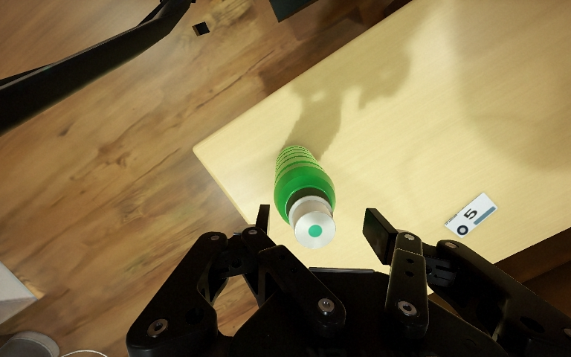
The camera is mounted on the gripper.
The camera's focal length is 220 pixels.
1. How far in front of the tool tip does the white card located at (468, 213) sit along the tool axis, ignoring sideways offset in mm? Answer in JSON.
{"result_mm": 201}
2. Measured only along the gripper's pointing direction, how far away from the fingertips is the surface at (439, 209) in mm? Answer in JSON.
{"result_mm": 202}
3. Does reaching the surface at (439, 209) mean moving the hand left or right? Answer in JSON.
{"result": "right"}
